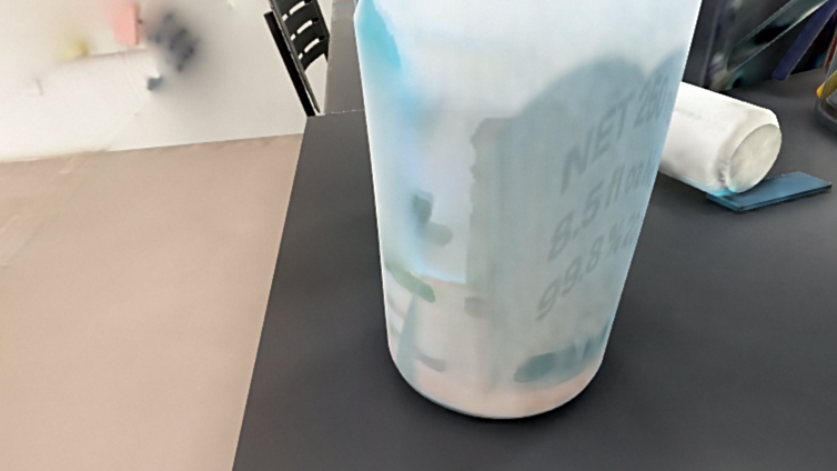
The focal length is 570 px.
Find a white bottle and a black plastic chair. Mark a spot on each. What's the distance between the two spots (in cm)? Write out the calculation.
White bottle: pixel (491, 97), depth ≈ 8.9 cm
Black plastic chair: pixel (290, 64), depth ≈ 91.2 cm
Gap in the image plane ≈ 40.2 cm
Depth gap = 91.2 − 8.9 = 82.3 cm
Straight-line distance = √(gap in the image plane² + depth gap²) = √(40.2² + 82.3²) = 91.6 cm
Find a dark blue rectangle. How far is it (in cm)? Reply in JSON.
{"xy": [807, 183], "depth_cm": 21.5}
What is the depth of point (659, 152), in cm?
10.7
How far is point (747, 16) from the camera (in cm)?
27.8
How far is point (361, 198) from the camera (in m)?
0.245
